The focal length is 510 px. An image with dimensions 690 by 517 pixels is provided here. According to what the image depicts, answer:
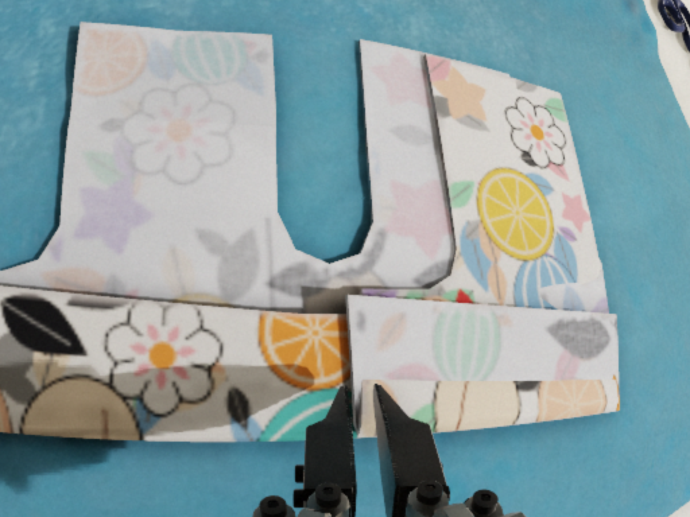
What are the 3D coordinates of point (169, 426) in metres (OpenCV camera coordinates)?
(-0.063, 0.060, 0.169)

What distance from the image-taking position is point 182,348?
0.579 ft

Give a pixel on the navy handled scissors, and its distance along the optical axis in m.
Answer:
[665, 2], 0.412 m

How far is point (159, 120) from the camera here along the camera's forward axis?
0.20 meters

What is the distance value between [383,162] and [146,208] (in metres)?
0.11

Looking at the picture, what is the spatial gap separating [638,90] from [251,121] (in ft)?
0.97

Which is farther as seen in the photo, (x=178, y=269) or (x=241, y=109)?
(x=241, y=109)

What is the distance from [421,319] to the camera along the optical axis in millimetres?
206

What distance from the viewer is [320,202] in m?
0.22

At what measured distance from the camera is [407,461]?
12.7 centimetres

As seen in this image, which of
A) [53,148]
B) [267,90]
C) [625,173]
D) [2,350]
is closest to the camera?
[2,350]

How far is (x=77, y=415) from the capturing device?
0.523 feet

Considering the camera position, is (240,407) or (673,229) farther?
(673,229)

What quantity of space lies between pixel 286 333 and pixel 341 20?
0.558 ft

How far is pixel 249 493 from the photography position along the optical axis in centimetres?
17.9

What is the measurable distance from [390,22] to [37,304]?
227mm

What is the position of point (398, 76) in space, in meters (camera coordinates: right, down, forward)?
(0.028, -0.094, 0.253)

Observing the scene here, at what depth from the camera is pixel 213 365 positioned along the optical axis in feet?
0.59
